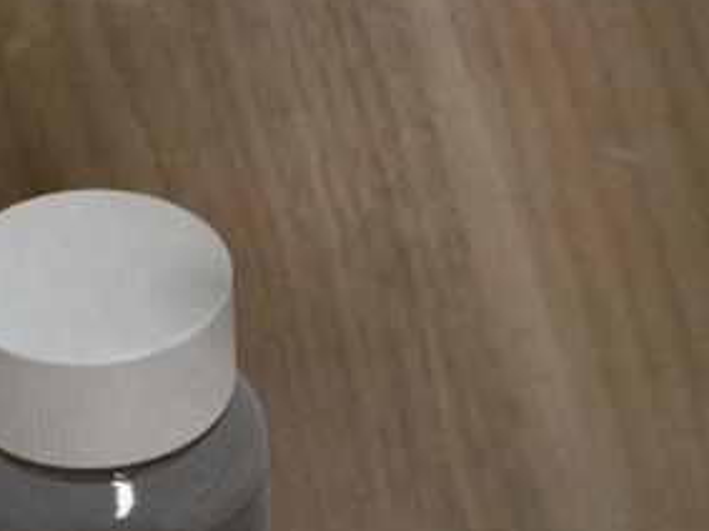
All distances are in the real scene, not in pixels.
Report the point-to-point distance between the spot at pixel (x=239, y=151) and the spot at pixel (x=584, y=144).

6 cm

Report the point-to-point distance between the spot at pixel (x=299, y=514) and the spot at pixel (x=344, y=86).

11 cm

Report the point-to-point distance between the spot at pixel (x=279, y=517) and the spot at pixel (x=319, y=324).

5 cm

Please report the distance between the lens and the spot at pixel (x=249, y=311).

61 cm

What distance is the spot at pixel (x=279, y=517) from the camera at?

57 cm

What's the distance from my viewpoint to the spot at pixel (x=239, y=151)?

64 cm

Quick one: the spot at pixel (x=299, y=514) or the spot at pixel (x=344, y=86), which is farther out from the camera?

the spot at pixel (x=344, y=86)

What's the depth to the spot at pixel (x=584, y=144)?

65 cm

